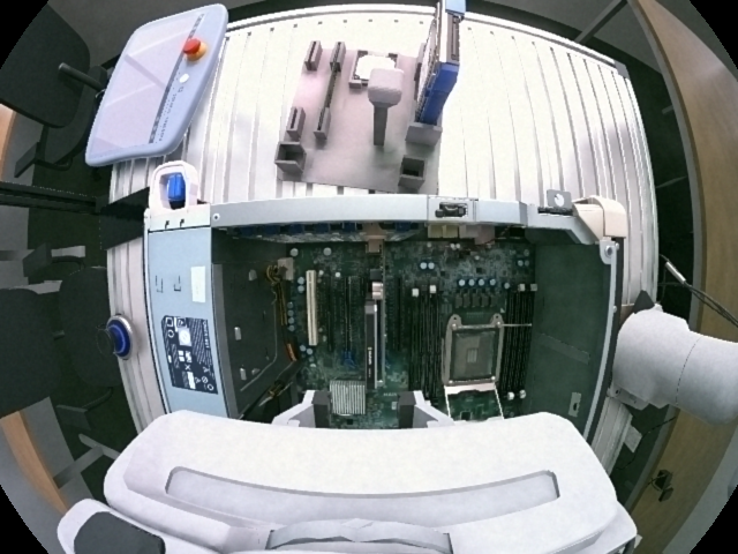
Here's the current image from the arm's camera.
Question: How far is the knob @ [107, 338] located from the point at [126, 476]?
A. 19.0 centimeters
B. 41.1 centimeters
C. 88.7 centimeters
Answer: B. 41.1 centimeters

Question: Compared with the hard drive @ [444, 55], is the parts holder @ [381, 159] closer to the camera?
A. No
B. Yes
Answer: A. No

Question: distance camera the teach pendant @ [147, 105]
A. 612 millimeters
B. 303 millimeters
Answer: B. 303 millimeters

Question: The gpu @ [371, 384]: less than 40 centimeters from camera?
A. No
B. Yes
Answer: B. Yes

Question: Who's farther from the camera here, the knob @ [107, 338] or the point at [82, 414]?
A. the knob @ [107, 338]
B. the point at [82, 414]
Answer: B. the point at [82, 414]

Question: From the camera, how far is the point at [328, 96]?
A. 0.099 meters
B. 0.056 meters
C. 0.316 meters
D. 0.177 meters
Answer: C. 0.316 meters

